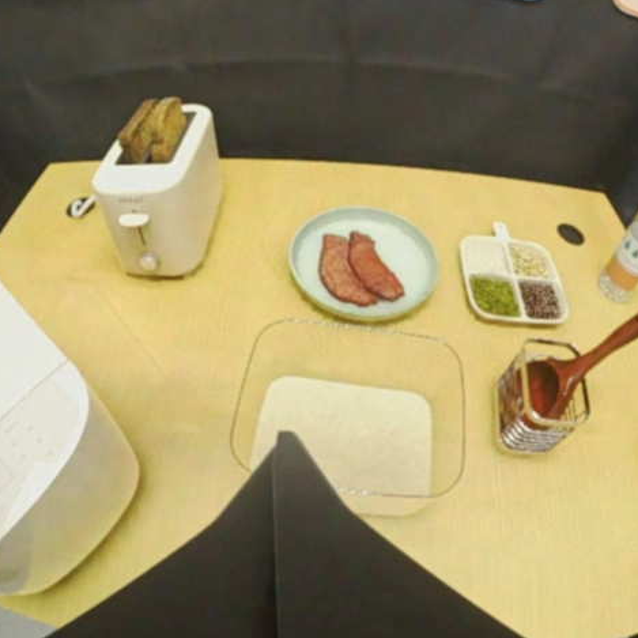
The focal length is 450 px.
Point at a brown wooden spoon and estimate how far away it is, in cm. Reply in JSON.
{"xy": [548, 393], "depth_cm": 45.1}
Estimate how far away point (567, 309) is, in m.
0.566
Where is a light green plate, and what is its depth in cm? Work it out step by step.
Position in the image: (419, 255)
Opposite edges: (289, 263), (439, 263)
Apparent size = 439 - 289 = 150 px
Actual size: about 21.0 cm
Distance from the camera = focal length * actual size / apparent size = 450 * 21.0 / 150 = 63.0 cm
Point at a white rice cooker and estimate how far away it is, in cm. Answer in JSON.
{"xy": [21, 442], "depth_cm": 27.2}
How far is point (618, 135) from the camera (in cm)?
70.0
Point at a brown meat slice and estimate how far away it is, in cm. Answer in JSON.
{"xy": [362, 271], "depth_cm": 60.5}
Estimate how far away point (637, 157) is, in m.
0.708
